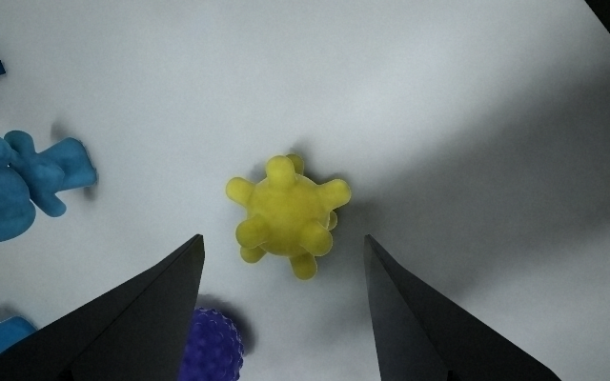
How far is pixel (x=468, y=320) from me, looking through this camera?
Answer:
0.073 m.
How much is the distance from the yellow toy at (x=306, y=221) to the blue toy at (x=66, y=154)?
Answer:
0.226 m.
What distance is pixel (x=194, y=110) from the camera at?
Answer:
0.199 m.
What depth would a depth sensor at the camera report for the yellow toy at (x=306, y=221)?
Answer:
0.145 m.
Tell me if the blue toy at (x=66, y=154) is nearer to the camera than 0.1 m. (Y/N)
Answer:
N.
Estimate depth: pixel (x=288, y=132).
Answer:
0.183 m.
From where the camera is, is pixel (x=32, y=73) the more distant one compared to pixel (x=283, y=0)? (Y/N)
Answer:
Y.
Is pixel (x=549, y=344) at a shallower depth than pixel (x=578, y=51)? (Y/N)
Answer:
N.
